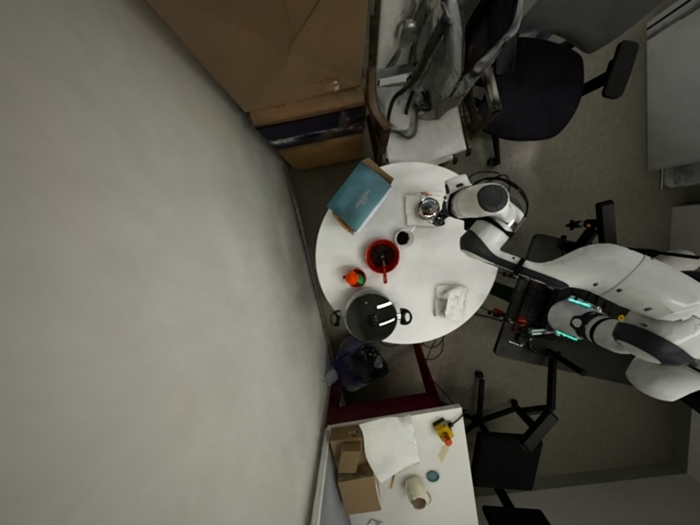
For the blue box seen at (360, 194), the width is 17.1 cm.
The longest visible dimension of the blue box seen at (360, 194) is 26.7 cm.
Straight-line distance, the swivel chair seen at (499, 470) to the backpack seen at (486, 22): 252.1 cm.
